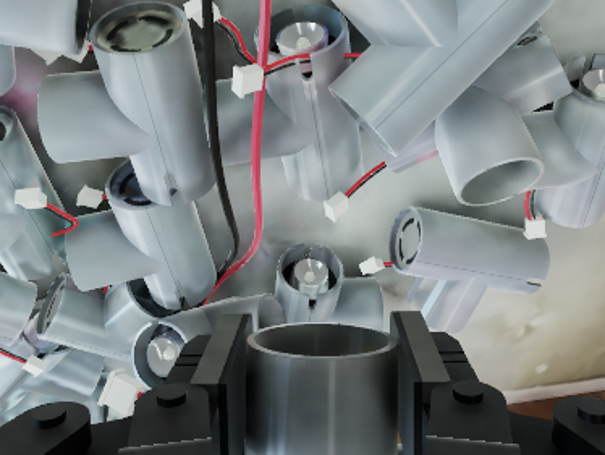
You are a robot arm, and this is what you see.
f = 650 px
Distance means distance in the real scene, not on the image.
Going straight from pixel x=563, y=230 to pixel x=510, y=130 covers 14.7 centimeters.
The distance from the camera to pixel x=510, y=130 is 22.1 centimeters.
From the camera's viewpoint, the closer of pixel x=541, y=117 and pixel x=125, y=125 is pixel x=125, y=125.
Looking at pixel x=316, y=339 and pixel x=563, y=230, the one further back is pixel x=563, y=230.
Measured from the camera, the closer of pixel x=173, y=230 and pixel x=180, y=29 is pixel x=180, y=29.
